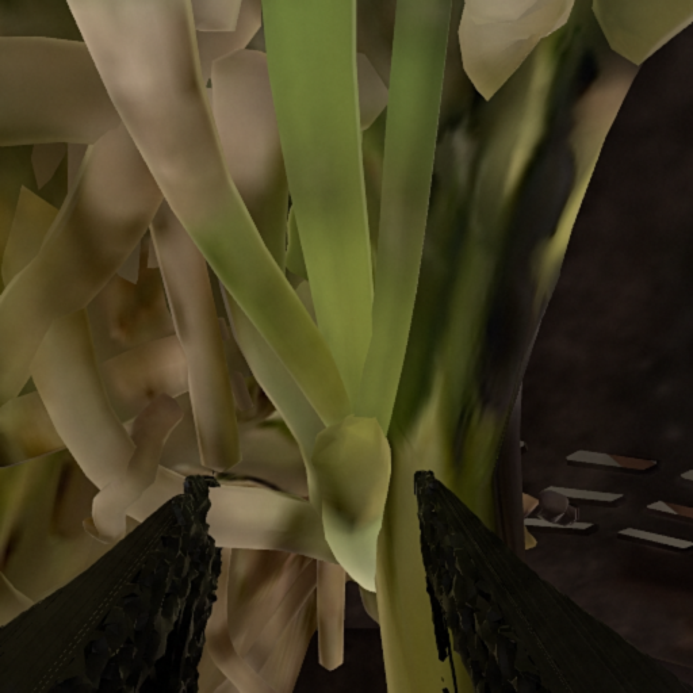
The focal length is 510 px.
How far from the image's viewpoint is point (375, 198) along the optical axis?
0.296ft

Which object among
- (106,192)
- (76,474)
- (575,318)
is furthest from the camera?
(575,318)

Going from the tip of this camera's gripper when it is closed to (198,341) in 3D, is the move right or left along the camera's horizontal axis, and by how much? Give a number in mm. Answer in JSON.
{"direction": "left", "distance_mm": 20}

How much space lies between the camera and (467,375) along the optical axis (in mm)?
91

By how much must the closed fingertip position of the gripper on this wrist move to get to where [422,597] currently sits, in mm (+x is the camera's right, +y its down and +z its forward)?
(18, 11, -15)

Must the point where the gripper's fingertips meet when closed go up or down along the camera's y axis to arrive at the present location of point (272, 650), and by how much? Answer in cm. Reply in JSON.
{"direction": "down", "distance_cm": 5.2}

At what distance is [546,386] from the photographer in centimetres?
13.5

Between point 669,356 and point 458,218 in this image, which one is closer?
point 458,218

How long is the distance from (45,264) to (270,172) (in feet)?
0.12

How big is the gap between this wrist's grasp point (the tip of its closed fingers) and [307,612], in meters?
0.07

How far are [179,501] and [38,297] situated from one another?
0.04 metres

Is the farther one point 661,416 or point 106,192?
point 661,416

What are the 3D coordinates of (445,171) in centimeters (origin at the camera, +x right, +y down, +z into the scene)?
(1.7, -3.0, 8.6)

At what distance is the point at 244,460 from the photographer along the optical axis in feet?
0.35

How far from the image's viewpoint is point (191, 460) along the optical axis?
0.10m

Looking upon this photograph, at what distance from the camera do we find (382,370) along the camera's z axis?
81 millimetres

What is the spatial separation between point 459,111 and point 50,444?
0.274 ft

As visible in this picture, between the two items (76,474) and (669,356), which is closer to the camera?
(76,474)

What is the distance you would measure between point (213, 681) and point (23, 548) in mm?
64

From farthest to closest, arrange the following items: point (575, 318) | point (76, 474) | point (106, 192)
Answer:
point (575, 318) > point (76, 474) > point (106, 192)

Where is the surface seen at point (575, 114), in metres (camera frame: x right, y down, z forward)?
(0.042, -0.042, 0.092)

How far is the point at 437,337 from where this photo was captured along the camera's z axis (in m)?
0.10

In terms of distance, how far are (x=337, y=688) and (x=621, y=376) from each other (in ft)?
0.43

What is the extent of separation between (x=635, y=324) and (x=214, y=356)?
0.331 feet

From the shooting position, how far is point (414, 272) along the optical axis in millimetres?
75

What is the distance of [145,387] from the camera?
85 mm

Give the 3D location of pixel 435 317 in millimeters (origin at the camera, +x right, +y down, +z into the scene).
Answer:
(17, -6, 97)
